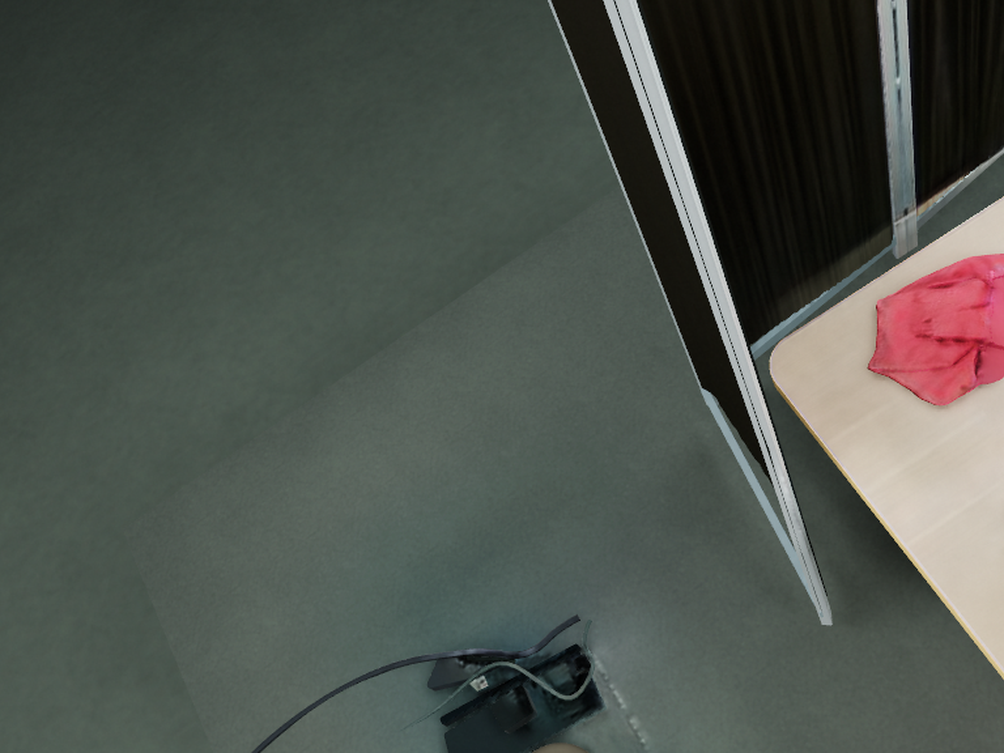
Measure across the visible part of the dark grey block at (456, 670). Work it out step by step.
Physical span ≈ 13.4 cm
Edges: (430, 677), (496, 661)
Span in the image = √((496 − 430)² + (677 − 661)²) = 68 px
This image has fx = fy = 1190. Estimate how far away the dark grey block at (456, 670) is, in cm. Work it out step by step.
Depth = focal length × physical span ÷ span in the image = 1190 × 13.4 ÷ 68 = 234.5 cm
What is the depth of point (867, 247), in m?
2.286
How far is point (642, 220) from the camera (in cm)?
181.4
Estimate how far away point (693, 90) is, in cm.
171.8
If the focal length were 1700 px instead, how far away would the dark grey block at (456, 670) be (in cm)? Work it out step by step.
Depth = focal length × physical span ÷ span in the image = 1700 × 13.4 ÷ 68 = 335.0 cm
